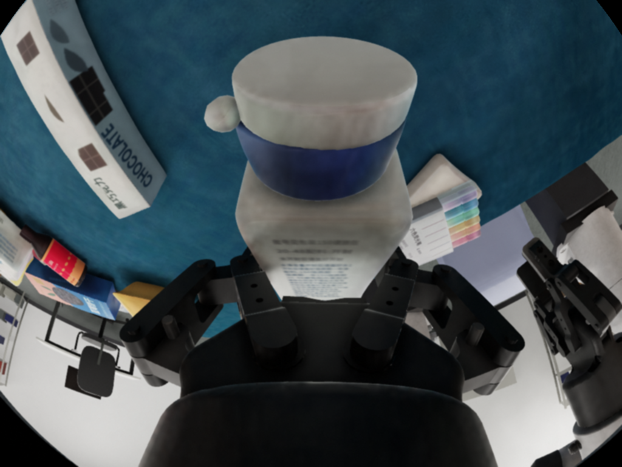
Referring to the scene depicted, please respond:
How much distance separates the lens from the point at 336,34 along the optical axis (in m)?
0.14

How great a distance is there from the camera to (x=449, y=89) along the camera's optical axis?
16.6 centimetres

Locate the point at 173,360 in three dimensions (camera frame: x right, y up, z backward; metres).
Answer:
(-0.044, -0.040, -0.065)

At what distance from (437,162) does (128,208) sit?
11.29 inches

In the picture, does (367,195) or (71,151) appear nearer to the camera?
(367,195)

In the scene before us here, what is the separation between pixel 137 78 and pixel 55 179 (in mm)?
193

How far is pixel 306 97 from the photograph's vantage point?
0.04 metres

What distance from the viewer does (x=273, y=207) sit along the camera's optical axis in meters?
0.08

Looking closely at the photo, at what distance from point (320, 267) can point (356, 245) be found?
27mm

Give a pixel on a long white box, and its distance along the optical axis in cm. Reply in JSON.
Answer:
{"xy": [79, 112], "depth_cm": 11.3}

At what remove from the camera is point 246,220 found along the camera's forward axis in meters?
0.08

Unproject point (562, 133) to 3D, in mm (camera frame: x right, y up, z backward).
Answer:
(303, 120, -180)

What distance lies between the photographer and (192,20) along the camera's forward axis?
0.12 metres

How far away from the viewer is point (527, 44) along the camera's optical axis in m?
0.12

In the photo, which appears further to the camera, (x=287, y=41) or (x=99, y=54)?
(x=99, y=54)

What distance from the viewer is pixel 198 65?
14.5 cm

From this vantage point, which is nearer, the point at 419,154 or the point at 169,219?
the point at 419,154

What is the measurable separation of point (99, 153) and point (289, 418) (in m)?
0.22

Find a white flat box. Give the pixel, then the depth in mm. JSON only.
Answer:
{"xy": [432, 182], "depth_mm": 218}
